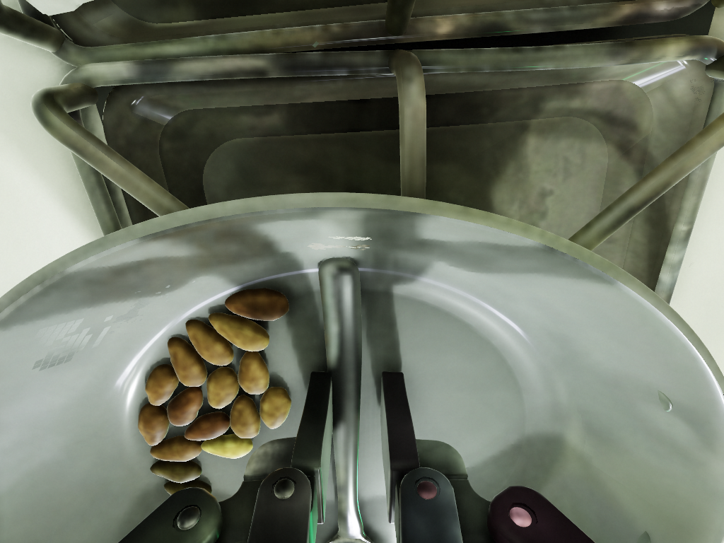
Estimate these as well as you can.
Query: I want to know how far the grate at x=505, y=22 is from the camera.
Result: 4.7 inches.
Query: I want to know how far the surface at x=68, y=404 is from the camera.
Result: 4.3 inches.
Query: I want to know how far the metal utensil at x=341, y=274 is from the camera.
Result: 4.1 inches.
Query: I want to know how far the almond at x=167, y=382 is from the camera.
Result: 4.7 inches.
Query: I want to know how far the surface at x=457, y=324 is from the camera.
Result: 4.7 inches.
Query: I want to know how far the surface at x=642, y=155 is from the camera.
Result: 5.8 inches.
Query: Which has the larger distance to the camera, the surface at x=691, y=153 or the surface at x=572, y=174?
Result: The surface at x=572, y=174.
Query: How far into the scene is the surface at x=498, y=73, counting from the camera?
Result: 5.1 inches.
